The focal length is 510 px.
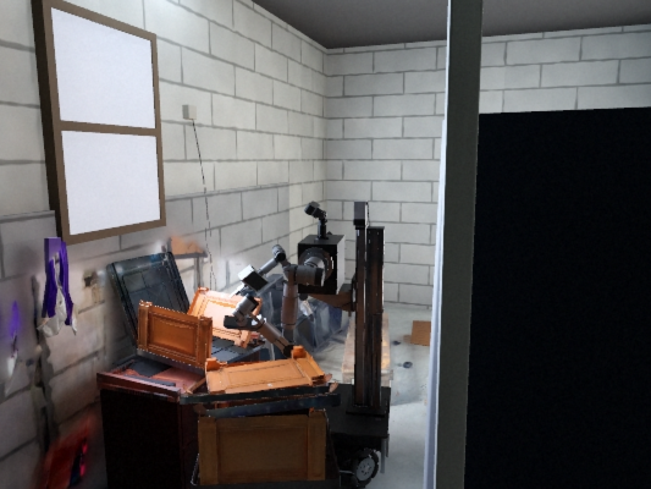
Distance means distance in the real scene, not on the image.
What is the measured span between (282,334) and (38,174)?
1154 millimetres

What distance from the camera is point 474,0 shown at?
0.709m

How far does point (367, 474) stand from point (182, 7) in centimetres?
261.6

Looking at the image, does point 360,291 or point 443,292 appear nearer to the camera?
point 443,292

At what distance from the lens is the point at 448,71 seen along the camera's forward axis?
0.730 metres

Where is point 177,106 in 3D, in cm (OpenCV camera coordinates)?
(-82.0, -76.2, 278.9)

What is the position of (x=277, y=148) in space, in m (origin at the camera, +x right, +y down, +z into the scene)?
(-0.387, -0.778, 4.093)

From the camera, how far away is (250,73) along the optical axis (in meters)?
3.585

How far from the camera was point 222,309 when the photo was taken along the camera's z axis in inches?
96.30

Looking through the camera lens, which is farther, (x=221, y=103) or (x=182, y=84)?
(x=221, y=103)

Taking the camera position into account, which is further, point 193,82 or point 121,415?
point 193,82

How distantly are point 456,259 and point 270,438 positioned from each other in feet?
3.289

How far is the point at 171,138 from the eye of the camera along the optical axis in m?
2.752

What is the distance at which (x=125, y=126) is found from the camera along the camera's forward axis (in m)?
2.325

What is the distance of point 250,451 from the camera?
4.990ft

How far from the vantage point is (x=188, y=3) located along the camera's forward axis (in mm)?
2834

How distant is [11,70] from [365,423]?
2.038 metres
